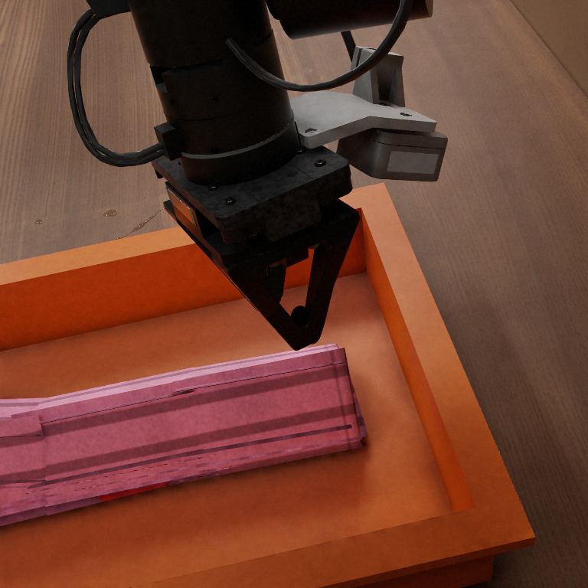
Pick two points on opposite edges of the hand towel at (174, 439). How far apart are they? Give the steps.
Real size ≈ 7.1 cm
Edges: (160, 373), (184, 482)
Apparent size = √((184 - 160)² + (482 - 373)²) = 112 px
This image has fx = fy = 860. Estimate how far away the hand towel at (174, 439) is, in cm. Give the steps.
Depth = focal length · real size / apparent size = 860 · 7.1 / 112 = 54.5 cm
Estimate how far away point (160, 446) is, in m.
0.509
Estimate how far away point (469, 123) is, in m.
0.757
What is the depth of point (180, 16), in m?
0.344
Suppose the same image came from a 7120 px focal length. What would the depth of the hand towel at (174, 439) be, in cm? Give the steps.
Depth = focal length · real size / apparent size = 7120 · 7.1 / 112 = 451.4 cm
